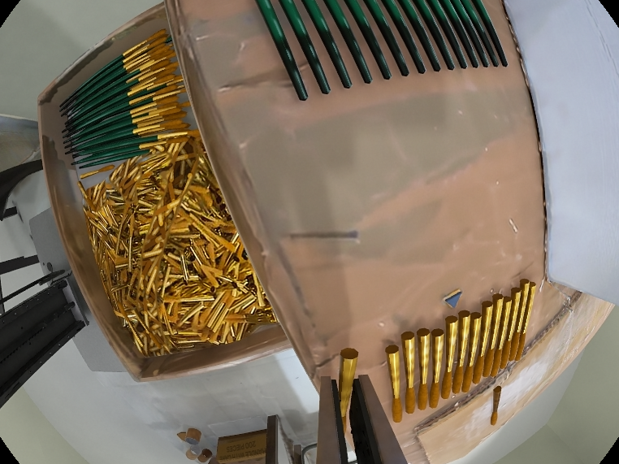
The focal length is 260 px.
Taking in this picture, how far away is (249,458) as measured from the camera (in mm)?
861

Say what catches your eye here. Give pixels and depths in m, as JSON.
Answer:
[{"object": "finished brush", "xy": [176, 123], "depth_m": 0.238}, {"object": "green handle", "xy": [334, 55], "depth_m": 0.078}, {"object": "brown cardboard strip", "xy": [524, 386], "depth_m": 0.136}]

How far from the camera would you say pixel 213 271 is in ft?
0.783

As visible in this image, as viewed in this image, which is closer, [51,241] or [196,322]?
[196,322]

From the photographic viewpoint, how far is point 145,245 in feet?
0.773

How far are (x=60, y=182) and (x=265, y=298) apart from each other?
0.309 metres

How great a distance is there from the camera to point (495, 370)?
119mm

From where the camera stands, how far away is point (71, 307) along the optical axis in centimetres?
44.6

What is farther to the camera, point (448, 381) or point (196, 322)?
point (196, 322)

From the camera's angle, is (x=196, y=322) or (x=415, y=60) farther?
(x=196, y=322)

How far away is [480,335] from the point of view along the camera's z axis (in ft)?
0.370

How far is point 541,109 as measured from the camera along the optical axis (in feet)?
0.292

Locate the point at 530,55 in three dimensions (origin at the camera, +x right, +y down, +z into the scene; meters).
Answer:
(0.125, -0.100, 0.080)

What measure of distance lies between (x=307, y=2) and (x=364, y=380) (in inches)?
5.85

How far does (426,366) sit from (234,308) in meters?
0.205

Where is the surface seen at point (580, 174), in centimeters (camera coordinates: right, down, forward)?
(14.4, -3.1, 7.8)

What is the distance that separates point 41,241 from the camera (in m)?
0.462
